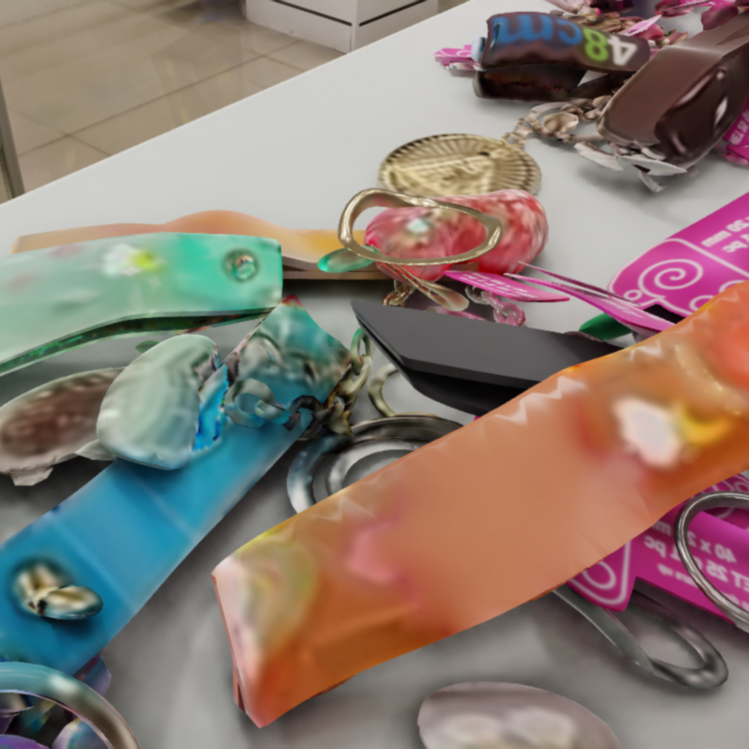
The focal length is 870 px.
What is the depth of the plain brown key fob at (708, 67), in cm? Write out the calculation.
Physical size ≈ 2.7 cm
Edge pixels: (681, 41), (746, 104)
Size in the image = √((746 - 681)² + (104 - 41)²) = 91 px
Depth = focal length · physical size / size in the image = 870 · 2.7 / 91 = 25.8 cm
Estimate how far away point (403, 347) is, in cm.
12.4
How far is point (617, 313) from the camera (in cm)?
13.7
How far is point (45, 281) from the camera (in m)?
0.156
